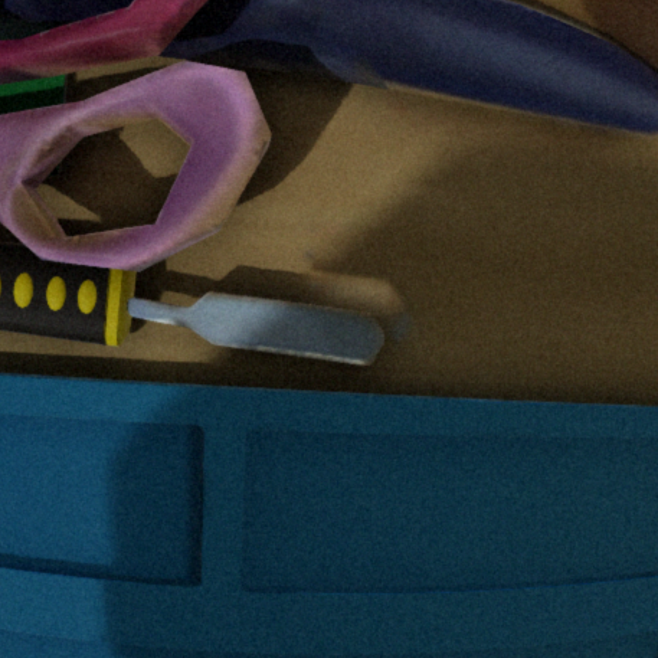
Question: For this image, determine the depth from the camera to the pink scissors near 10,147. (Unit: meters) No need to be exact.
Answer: 0.08

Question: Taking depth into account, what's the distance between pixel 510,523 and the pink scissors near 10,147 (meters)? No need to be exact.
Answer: 0.10

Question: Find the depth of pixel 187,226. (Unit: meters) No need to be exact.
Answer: 0.08

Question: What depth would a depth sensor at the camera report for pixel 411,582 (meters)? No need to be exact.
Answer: 0.11

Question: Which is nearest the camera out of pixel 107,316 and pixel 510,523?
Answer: pixel 107,316

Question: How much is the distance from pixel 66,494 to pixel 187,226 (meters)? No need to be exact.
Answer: 0.05

